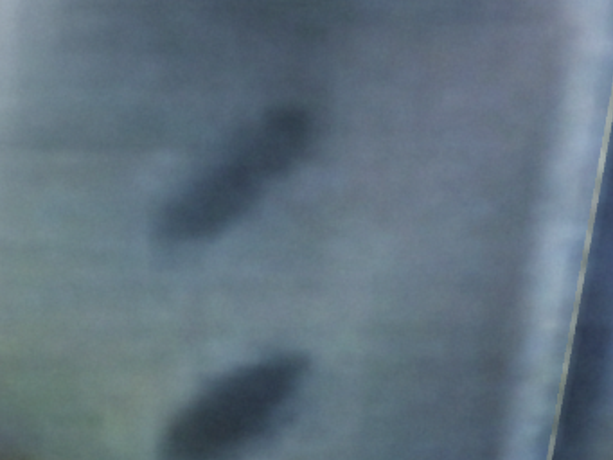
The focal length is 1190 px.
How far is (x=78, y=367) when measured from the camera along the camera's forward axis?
0.265 feet

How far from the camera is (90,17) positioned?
0.223 feet

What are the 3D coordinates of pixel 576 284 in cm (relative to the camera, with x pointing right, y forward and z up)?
(1.8, 8.0, -0.4)

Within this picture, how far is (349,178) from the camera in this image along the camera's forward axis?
7.5cm

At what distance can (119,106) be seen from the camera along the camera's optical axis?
7.1cm

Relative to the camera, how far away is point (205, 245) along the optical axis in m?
0.076

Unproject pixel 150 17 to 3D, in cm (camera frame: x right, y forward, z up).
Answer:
(-0.9, 6.8, 1.2)

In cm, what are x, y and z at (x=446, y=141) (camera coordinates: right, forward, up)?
(0.8, 7.4, 0.5)

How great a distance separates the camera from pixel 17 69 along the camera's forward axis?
69mm

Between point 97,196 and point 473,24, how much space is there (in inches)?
0.99

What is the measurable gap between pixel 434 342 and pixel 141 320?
0.78 inches

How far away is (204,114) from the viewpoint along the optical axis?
0.072 meters

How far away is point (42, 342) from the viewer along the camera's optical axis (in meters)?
0.079

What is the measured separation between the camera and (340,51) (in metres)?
0.070

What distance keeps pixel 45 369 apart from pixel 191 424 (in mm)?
11

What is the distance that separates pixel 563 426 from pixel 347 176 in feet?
0.087
